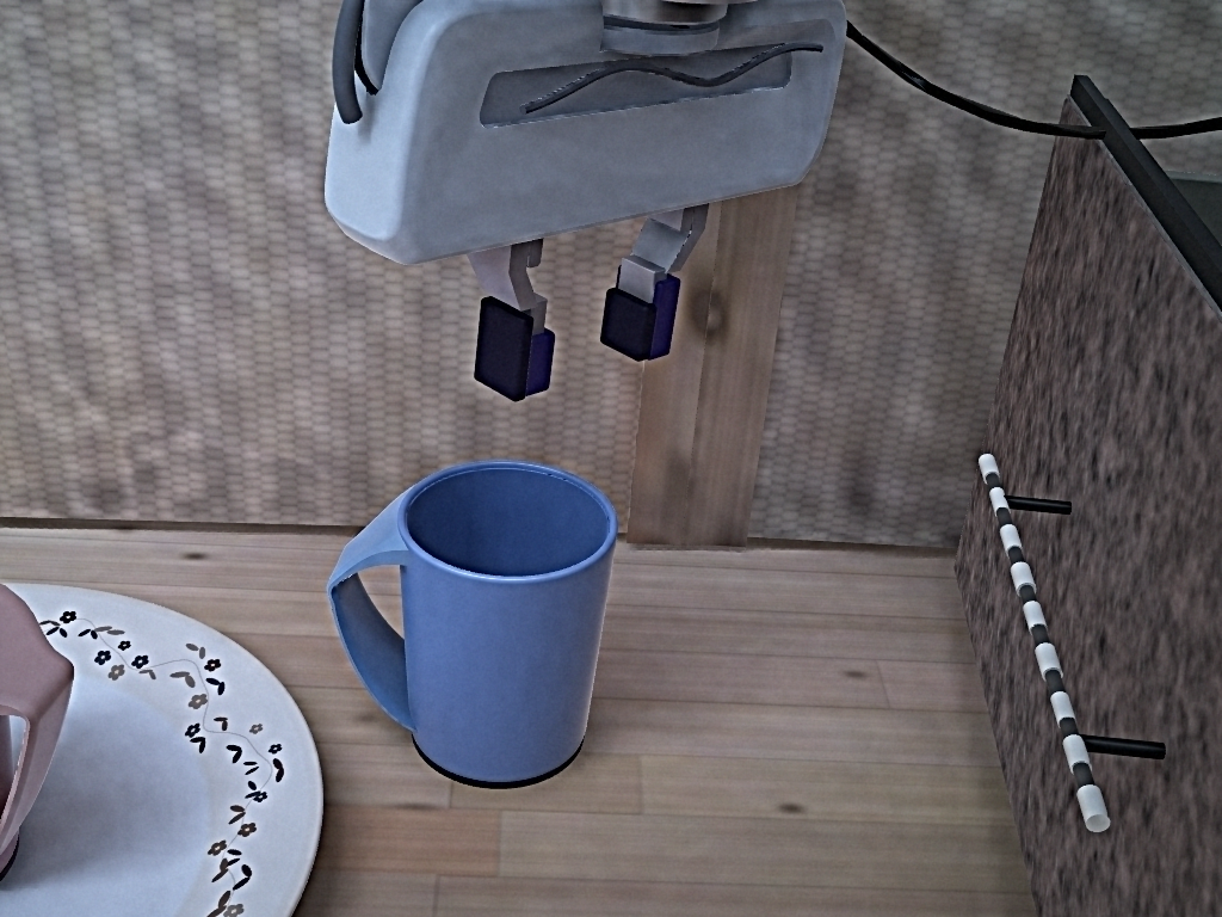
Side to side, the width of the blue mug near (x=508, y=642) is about 10.2 cm.
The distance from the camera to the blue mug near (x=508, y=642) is 51.5 cm.
